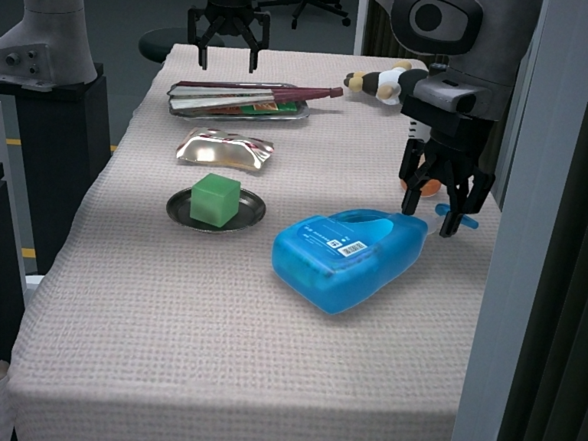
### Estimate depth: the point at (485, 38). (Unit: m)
0.888

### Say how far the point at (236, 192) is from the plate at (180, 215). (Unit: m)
0.089

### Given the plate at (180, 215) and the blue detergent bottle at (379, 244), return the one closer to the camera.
blue detergent bottle

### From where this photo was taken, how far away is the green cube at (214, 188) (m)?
1.019

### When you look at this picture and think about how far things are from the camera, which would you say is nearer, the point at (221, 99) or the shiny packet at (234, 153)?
shiny packet at (234, 153)

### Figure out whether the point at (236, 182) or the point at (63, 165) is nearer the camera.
point at (236, 182)

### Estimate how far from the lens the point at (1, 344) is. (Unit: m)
1.156

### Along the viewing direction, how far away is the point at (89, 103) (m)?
1.463

